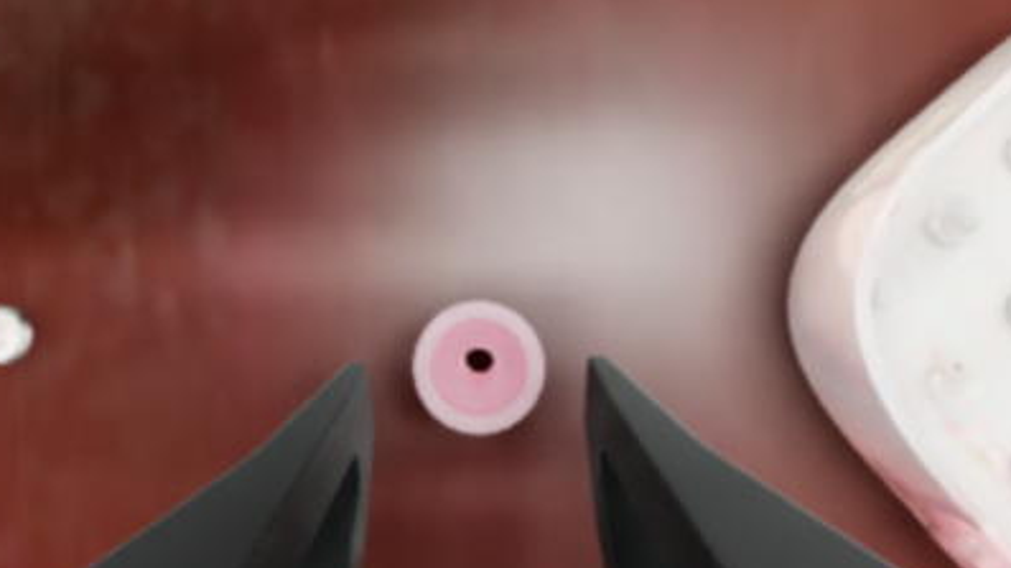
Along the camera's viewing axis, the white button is 15.1 cm out.
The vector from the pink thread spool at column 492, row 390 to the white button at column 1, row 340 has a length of 10.8 cm.
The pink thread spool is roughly 2.3 cm across.
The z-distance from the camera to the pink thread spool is 12.6 cm.
